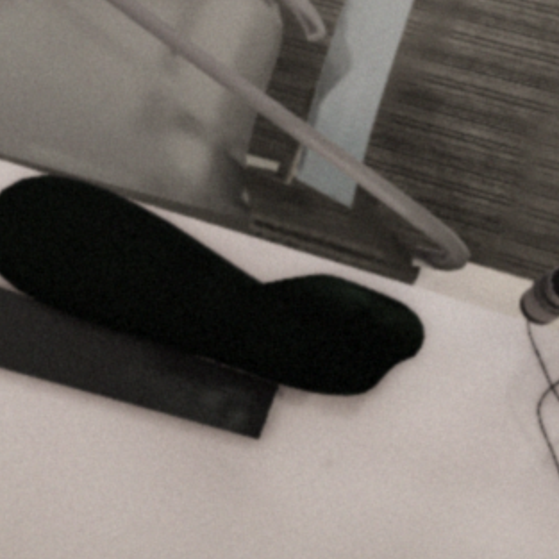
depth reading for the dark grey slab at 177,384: 1.24 m
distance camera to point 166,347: 1.25 m
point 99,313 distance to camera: 1.24 m
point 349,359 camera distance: 1.22 m
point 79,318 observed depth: 1.26 m
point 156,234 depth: 1.26 m
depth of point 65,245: 1.26 m
